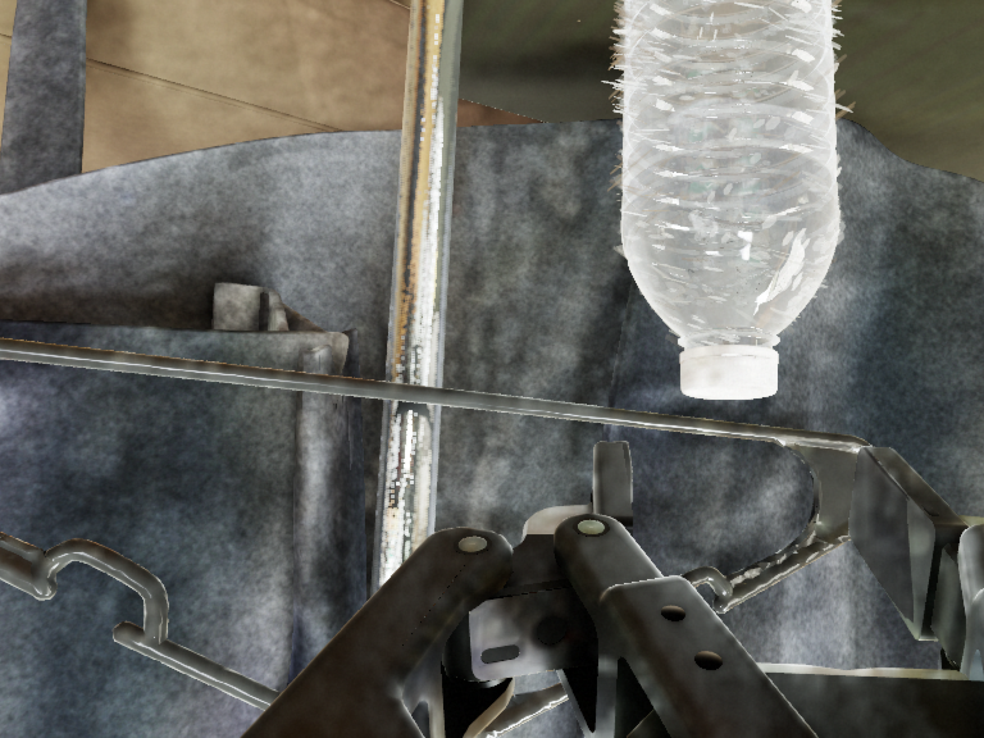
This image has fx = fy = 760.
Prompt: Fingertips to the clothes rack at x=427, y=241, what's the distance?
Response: About 193mm

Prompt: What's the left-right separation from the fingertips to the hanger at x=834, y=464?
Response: Right: 80mm

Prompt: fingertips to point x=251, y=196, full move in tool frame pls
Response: Left: 206mm, up: 43mm, forward: 235mm

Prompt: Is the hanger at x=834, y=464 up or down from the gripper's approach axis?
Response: Down

